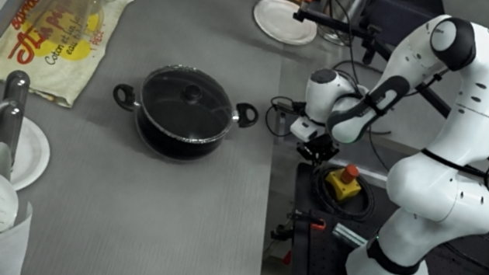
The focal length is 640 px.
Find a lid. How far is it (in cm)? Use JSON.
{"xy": [196, 96], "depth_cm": 158.3}
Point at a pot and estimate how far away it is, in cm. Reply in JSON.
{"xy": [154, 134], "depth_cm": 154.9}
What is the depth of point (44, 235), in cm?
134.2
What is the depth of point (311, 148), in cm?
180.7
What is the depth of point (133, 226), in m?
1.441
